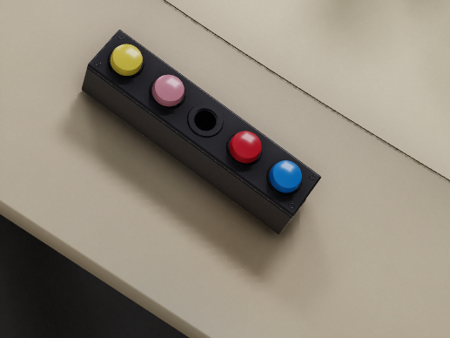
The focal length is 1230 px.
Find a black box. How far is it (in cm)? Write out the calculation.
Pixel: (238, 146)
Opposite edges: (95, 55), (300, 206)
Apparent size = √((300 − 95)² + (206 − 55)²) = 255 px
Physical size ≈ 17.0 cm
Depth = focal length × physical size / apparent size = 1230 × 17.0 / 255 = 82.0 cm
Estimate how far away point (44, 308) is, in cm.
157.6
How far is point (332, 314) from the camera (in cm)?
83.3
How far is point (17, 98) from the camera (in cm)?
84.2
